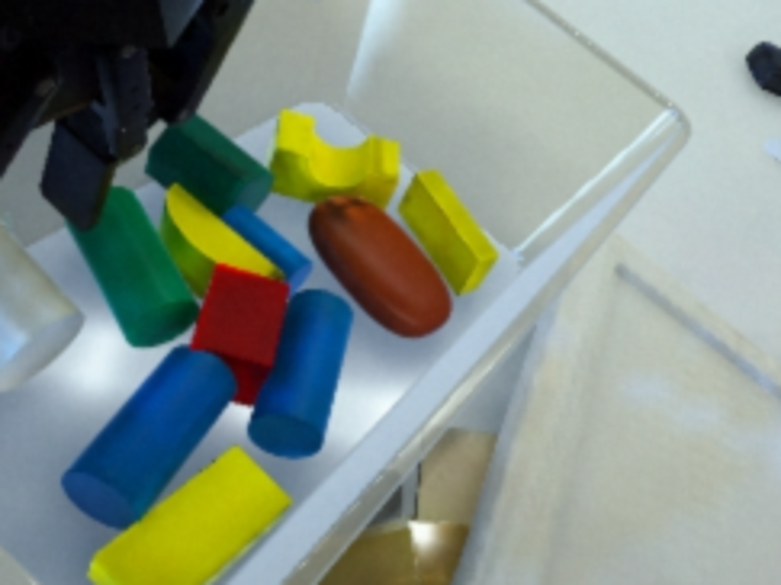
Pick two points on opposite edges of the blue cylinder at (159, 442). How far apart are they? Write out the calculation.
True size ≈ 2.8 cm
Edges: (120, 408), (183, 463)
Apparent size = √((183 - 120)² + (463 - 408)²) = 84 px
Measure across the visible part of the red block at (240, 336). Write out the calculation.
True size ≈ 3.0 cm
Edges: (196, 323), (275, 347)
Apparent size = √((275 - 196)² + (347 - 323)²) = 83 px
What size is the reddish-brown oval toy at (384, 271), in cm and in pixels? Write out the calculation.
True size ≈ 8.0 cm
Edges: (323, 199), (435, 331)
Apparent size = √((435 - 323)² + (331 - 199)²) = 173 px
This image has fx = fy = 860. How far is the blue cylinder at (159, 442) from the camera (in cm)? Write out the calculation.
Distance = focal length × true size / apparent size = 860 × 2.8 / 84 = 28.7 cm
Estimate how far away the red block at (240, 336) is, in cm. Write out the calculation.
Distance = focal length × true size / apparent size = 860 × 3.0 / 83 = 31.1 cm
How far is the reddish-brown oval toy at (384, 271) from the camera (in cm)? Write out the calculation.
Distance = focal length × true size / apparent size = 860 × 8.0 / 173 = 39.8 cm
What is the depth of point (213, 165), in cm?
36.8
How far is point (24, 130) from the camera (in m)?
0.204
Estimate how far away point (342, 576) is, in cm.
26.2
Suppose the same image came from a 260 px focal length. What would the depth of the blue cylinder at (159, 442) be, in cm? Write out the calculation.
Distance = focal length × true size / apparent size = 260 × 2.8 / 84 = 8.7 cm
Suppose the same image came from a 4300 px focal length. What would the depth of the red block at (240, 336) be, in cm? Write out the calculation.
Distance = focal length × true size / apparent size = 4300 × 3.0 / 83 = 155.4 cm
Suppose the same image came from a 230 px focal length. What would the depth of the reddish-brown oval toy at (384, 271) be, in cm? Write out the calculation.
Distance = focal length × true size / apparent size = 230 × 8.0 / 173 = 10.6 cm
